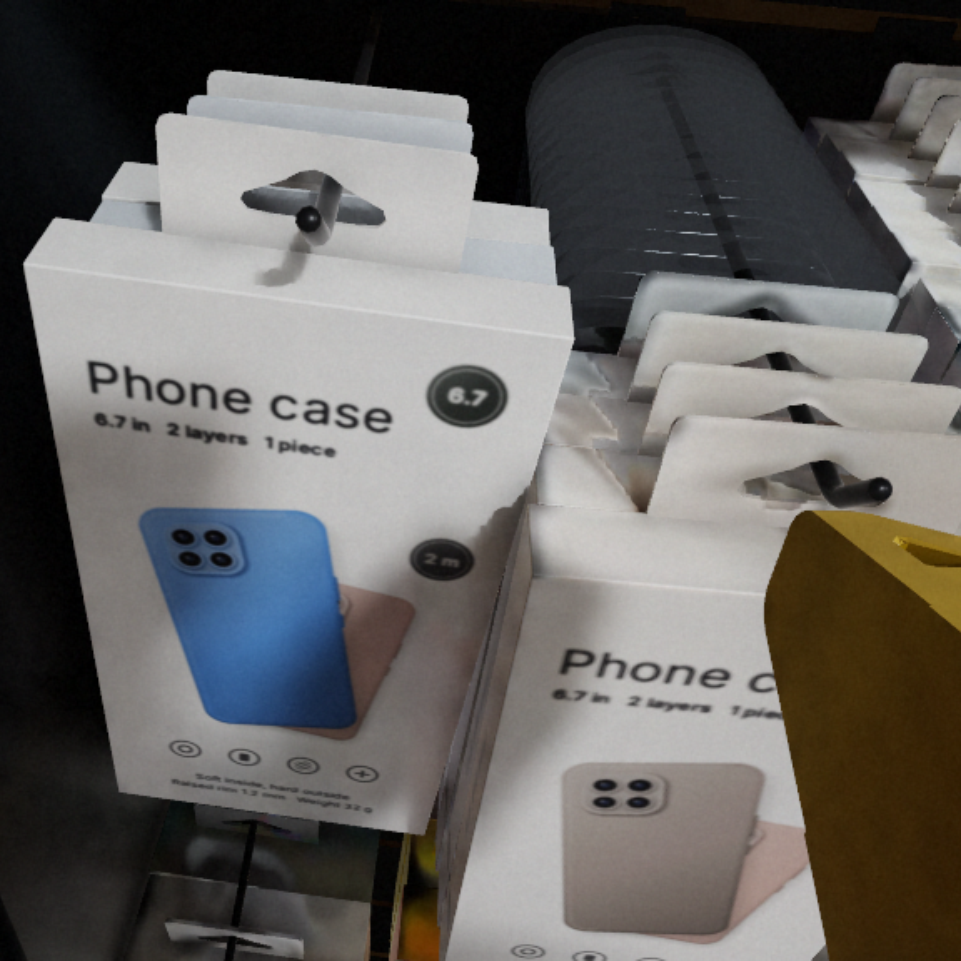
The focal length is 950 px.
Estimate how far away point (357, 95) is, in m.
0.179
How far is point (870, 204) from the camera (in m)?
0.249
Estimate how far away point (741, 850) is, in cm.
20.2
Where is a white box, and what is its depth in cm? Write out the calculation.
Pixel: (222, 441)
Opposite edges: (55, 438), (523, 505)
Size in the image = √((523 - 55)² + (505 - 438)²) = 473 px
Real size ≈ 8.7 cm
Distance from the camera = focal length × real size / size in the image = 950 × 8.7 / 473 = 17.5 cm
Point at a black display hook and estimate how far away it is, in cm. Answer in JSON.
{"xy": [312, 227], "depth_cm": 12.2}
